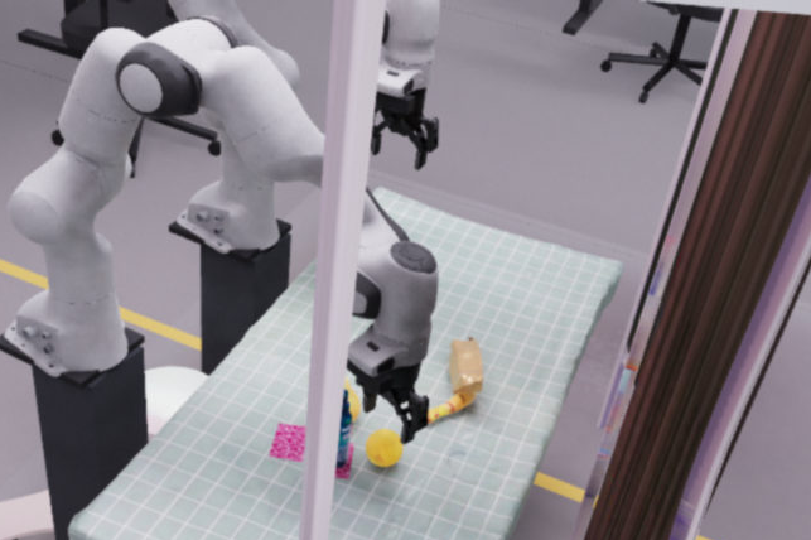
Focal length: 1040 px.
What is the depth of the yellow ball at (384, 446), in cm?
169.7
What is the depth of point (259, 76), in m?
1.422
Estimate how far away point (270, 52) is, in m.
2.035
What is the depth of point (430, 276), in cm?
149.3
